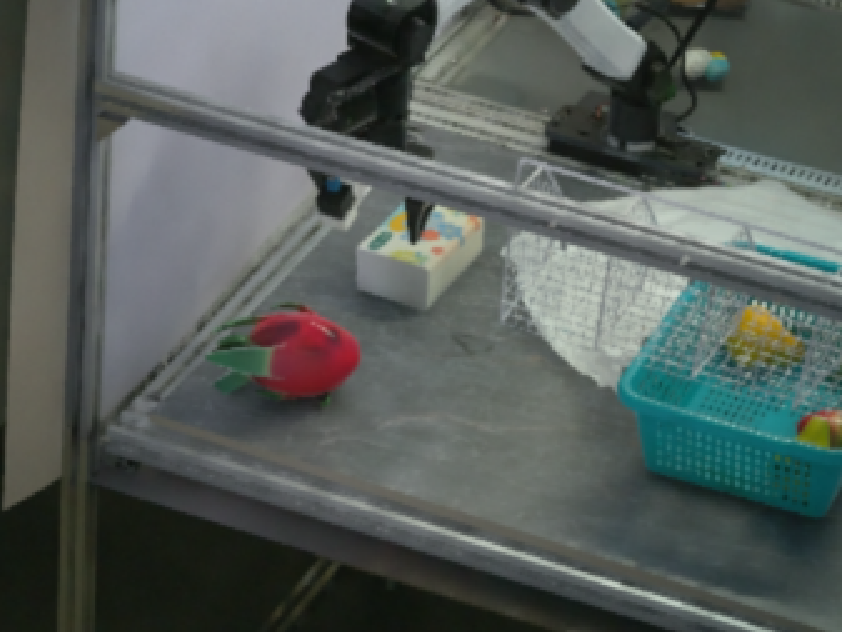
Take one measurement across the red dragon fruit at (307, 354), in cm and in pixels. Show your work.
True size ~ 15.4 cm
Endpoints: (215, 342), (359, 361)
Apparent size = sqrt((359 - 215)**2 + (361 - 342)**2) = 145 px
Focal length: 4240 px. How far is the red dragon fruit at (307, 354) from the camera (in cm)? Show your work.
Distance = focal length * true size / apparent size = 4240 * 15.4 / 145 = 450.3 cm
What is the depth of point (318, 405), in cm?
446.0
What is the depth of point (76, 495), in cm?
448.1
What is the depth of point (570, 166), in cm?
491.5
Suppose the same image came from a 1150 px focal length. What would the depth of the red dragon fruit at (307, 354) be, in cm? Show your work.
Distance = focal length * true size / apparent size = 1150 * 15.4 / 145 = 122.1 cm
